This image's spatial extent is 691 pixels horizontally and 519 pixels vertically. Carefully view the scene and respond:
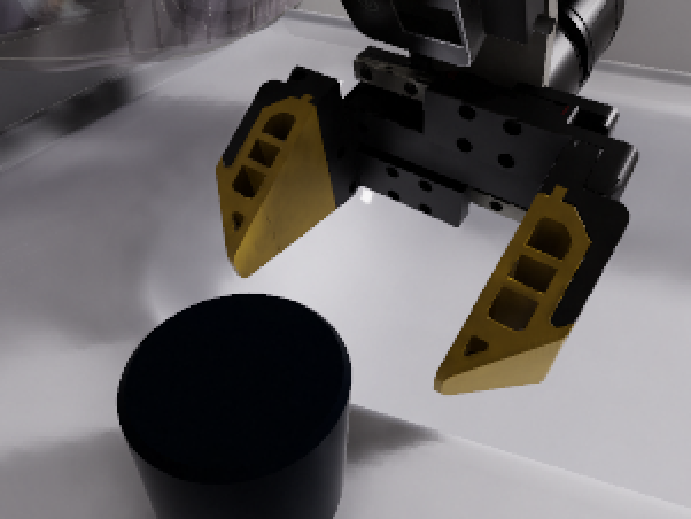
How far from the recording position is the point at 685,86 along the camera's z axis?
398 millimetres

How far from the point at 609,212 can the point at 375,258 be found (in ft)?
0.885

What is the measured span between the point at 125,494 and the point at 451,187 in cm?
15.0

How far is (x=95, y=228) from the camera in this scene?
240 millimetres

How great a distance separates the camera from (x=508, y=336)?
0.465ft

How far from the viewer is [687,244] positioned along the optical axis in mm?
403

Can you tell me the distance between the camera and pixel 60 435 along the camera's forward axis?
16.2 centimetres

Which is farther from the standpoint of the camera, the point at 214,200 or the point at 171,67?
the point at 171,67

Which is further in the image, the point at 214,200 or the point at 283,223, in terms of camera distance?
the point at 214,200

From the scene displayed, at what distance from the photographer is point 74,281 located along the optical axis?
8.39 inches

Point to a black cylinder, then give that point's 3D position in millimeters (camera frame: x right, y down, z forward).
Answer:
[203, 380], at (-31, 26, 117)

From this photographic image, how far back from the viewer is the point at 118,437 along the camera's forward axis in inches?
6.40

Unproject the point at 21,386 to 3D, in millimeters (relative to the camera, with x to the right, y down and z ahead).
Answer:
(-105, 41, 175)

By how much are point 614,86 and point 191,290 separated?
0.359 meters

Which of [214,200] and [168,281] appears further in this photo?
[214,200]

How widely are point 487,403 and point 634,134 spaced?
24.0 cm

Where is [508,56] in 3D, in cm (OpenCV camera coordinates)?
(5.4, -6.8, 16.7)

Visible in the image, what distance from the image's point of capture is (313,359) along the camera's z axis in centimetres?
12.3
